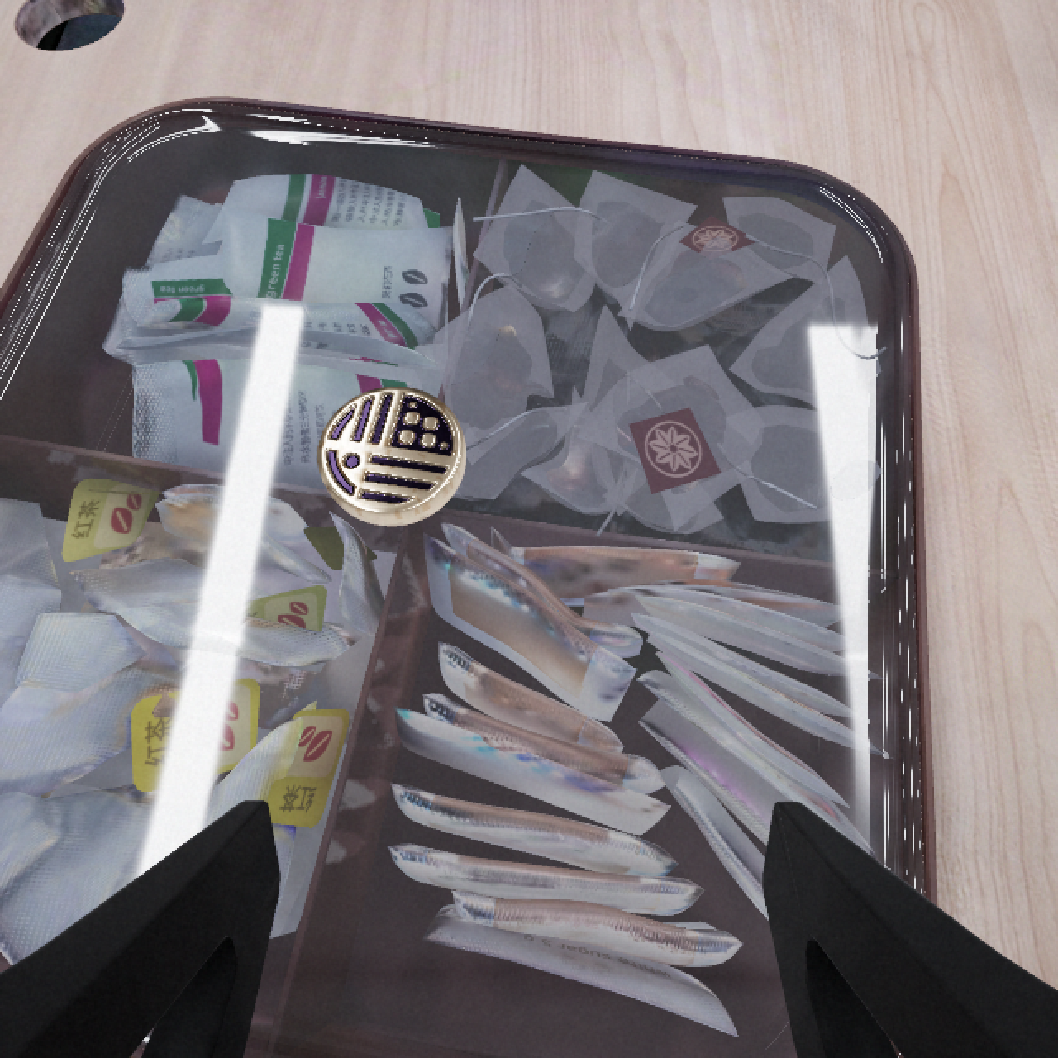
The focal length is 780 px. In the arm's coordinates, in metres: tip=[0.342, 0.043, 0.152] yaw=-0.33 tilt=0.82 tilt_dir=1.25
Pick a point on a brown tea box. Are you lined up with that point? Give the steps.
Brown tea box: pixel (9, 290)
Where the gripper would land if it went straight down: (527, 851)
Gap right in the picture: about -0.148 m
Gap up in the picture: about 0.148 m
Picture right, in the arm's axes = (cos(yaw), sin(yaw)) = (cos(-0.33), sin(-0.33)) = (0.946, -0.324)
Picture up, in the arm's axes = (-sin(yaw), cos(yaw)) = (0.324, 0.946)
Move = gap right * picture right + gap up * picture up = -0.148 * (0.946, -0.324) + 0.148 * (0.324, 0.946) = (-0.092, 0.188) m
New position = tip + move = (0.342, 0.043) + (-0.092, 0.188) = (0.250, 0.231) m
Distance to move = sqrt((-0.092)^2 + 0.188^2) = 0.209 m
Lined up (within 0.02 m)? 0.209 >= 0.02, so no
